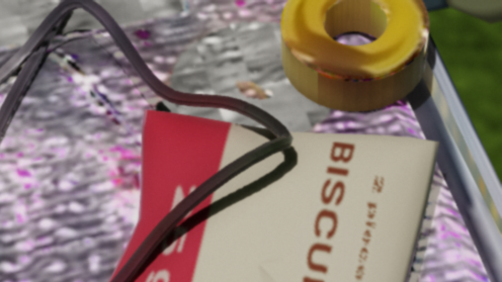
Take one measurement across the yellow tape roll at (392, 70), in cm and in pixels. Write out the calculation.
Physical span ≈ 4.6 cm
Edges: (281, 55), (428, 55)
Apparent span = 428 − 281 = 147 px
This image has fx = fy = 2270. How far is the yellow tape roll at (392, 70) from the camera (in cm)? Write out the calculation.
Depth = focal length × physical span ÷ apparent span = 2270 × 4.6 ÷ 147 = 71.0 cm
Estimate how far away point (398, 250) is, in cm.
65.5
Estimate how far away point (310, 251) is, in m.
0.650
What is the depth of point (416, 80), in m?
0.711
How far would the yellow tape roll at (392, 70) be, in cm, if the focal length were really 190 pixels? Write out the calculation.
Depth = focal length × physical span ÷ apparent span = 190 × 4.6 ÷ 147 = 5.9 cm
